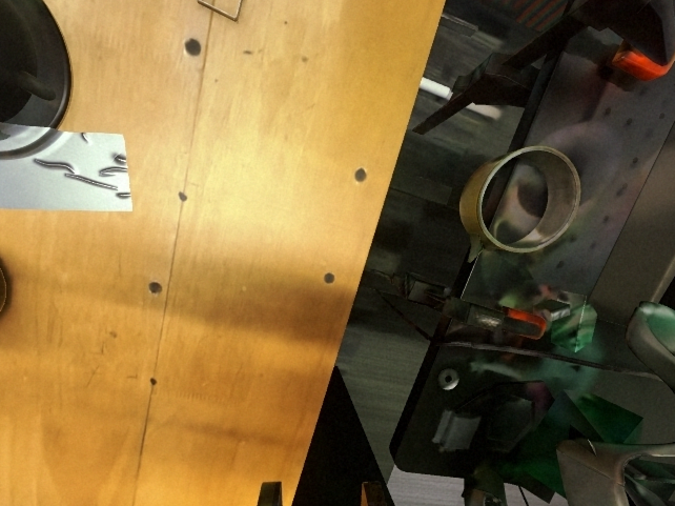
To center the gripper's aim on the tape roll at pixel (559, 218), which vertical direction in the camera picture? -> Up
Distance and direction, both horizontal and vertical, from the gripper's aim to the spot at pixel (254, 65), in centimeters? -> Left by 4.1 centimetres; up by 20.6 centimetres
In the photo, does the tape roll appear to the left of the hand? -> No
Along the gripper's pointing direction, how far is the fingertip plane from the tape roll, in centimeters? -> ~14.2 centimetres
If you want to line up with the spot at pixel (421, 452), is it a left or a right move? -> Right
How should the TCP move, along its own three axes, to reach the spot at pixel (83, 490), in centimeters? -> Left by 20.2 centimetres; down by 11.8 centimetres; forward by 9.0 centimetres
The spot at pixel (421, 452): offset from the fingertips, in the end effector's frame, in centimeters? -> Right by 11.6 centimetres; down by 14.0 centimetres; forward by 14.8 centimetres
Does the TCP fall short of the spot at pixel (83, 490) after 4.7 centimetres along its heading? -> Yes
